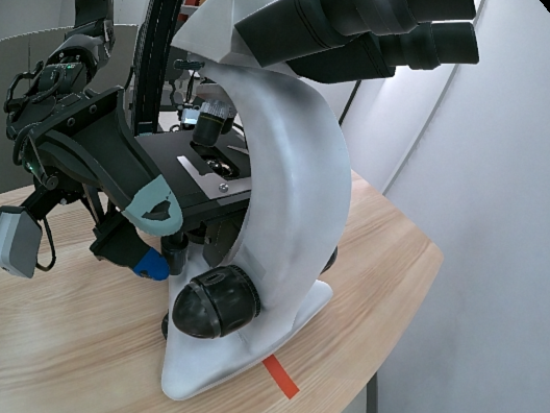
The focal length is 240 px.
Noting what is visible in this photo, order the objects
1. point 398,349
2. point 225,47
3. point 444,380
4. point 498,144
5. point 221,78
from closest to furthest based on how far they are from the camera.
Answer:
1. point 225,47
2. point 221,78
3. point 444,380
4. point 498,144
5. point 398,349

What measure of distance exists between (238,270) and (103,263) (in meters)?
0.242

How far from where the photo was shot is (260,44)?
0.104 meters

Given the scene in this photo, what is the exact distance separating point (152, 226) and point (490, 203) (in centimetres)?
103.3

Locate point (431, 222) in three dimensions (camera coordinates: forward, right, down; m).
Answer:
(0.991, 0.752, 0.068)

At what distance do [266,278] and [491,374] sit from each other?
81.6 centimetres

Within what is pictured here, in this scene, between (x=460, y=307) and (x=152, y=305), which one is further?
(x=460, y=307)

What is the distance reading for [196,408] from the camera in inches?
7.52

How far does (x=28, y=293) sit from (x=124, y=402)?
0.665ft

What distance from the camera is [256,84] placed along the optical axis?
13.4 centimetres

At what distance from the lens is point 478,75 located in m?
0.795

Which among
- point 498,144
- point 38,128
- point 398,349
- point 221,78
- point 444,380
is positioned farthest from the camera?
point 398,349

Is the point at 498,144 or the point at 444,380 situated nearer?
the point at 444,380

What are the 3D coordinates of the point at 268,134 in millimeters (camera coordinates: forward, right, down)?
(136, -4, -42)

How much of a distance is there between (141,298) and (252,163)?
0.824 ft

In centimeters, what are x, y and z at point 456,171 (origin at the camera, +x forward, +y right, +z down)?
(90.0, 84.7, -17.3)

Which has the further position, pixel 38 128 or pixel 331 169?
pixel 331 169

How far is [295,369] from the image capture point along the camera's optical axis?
266 millimetres

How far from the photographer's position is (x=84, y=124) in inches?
3.90

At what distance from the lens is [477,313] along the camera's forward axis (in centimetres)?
55.5

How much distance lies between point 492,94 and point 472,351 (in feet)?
3.468

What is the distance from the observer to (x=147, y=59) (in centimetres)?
39.6

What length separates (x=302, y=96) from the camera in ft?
0.495
